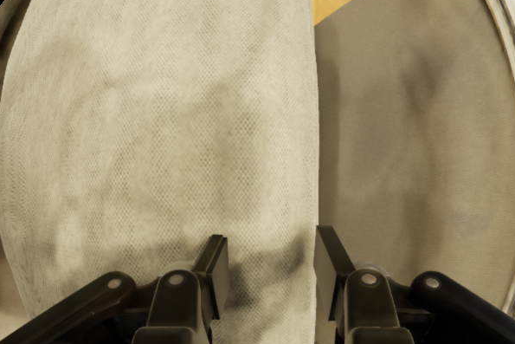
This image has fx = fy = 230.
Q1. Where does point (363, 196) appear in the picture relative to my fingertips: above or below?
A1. above

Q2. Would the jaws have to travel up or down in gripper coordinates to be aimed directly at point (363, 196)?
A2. down

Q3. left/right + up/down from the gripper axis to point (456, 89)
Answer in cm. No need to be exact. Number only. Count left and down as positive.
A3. [-23, -12]

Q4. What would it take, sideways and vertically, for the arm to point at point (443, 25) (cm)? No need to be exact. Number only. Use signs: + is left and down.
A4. [-23, -22]

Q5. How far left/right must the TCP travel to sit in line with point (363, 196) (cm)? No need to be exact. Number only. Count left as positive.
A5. -15

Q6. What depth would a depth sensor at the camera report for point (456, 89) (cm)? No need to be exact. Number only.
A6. 21

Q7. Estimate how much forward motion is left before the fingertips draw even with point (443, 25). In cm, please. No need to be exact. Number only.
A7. 16

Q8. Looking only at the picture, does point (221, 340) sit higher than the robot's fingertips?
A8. no

